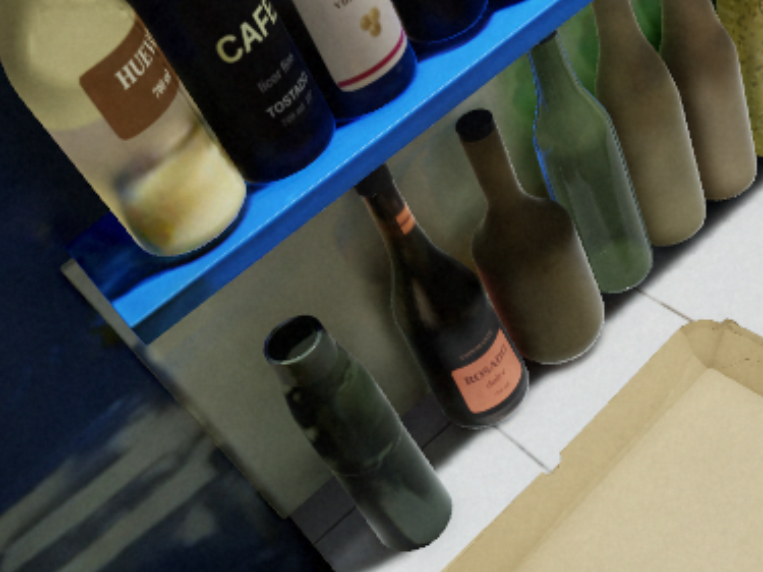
From the image, the width of the dark green thermos near (385,497) is estimated at 2.7 in.
The camera is separated from the coffee liqueur bottle near (218,43) by 23.7 in.
The camera is separated from the dark green thermos near (385,497) by 32.8 in.
